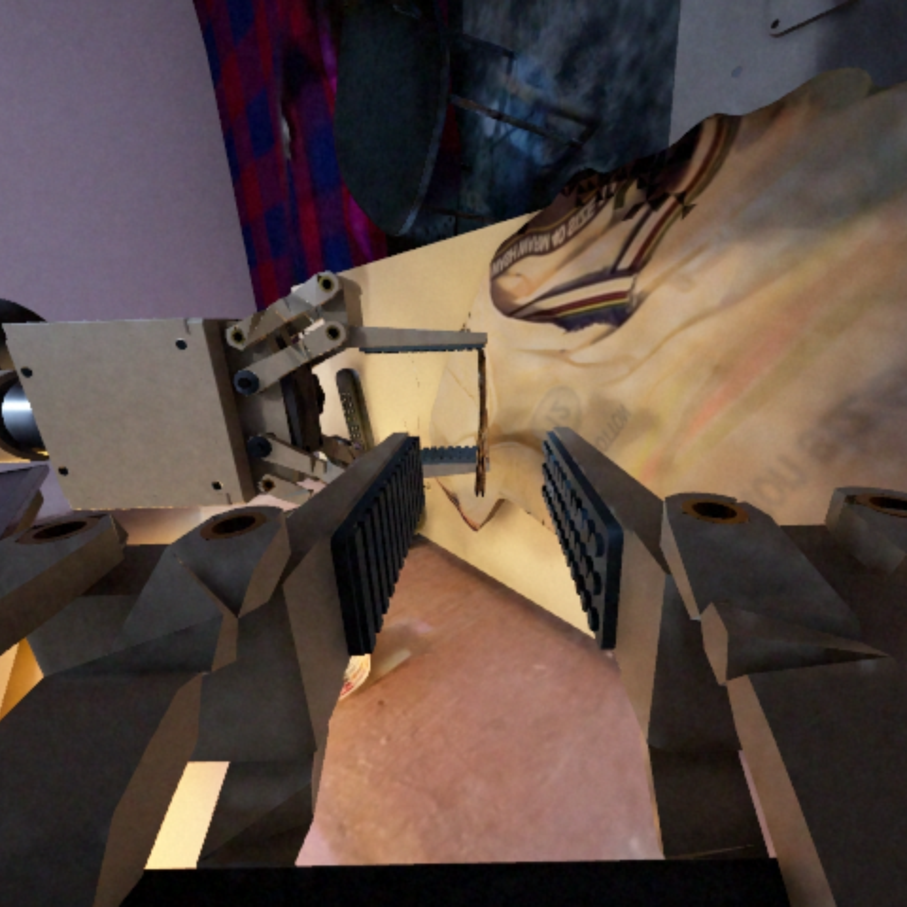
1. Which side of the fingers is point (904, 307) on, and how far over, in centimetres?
right: 17.9 centimetres
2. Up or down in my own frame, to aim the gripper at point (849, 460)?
down
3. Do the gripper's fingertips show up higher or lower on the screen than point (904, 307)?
lower
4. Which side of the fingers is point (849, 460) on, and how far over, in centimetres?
right: 16.6 centimetres
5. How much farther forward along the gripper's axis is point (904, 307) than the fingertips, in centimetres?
8.0 centimetres
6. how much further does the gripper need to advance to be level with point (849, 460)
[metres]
0.073 metres
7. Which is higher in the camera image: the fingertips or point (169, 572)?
the fingertips
